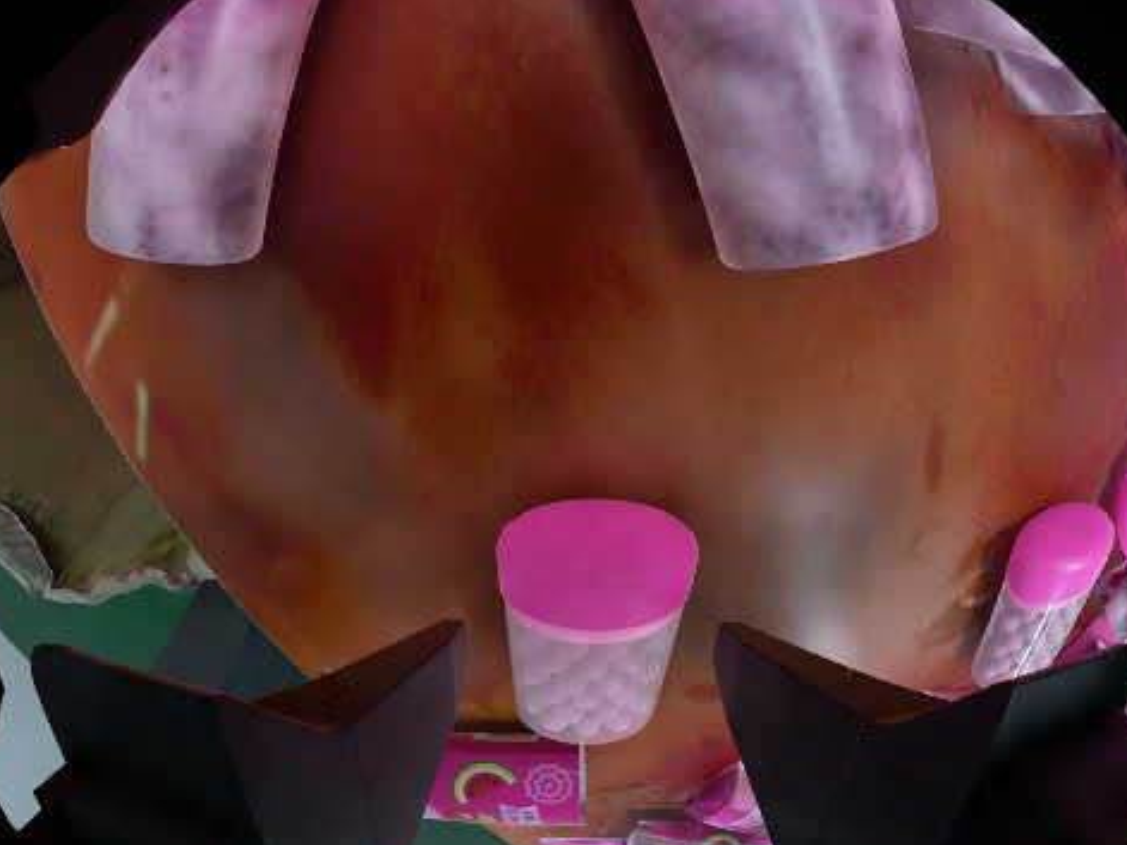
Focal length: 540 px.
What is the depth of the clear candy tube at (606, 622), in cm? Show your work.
True span ≈ 3.4 cm
Edges: (507, 622), (678, 622)
Span in pixels = 678 − 507 = 171 px
Distance = focal length × true span / span in pixels = 540 × 3.4 / 171 = 10.7 cm
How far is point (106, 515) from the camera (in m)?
0.376
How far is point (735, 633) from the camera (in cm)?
9.4
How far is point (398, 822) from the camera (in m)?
0.064
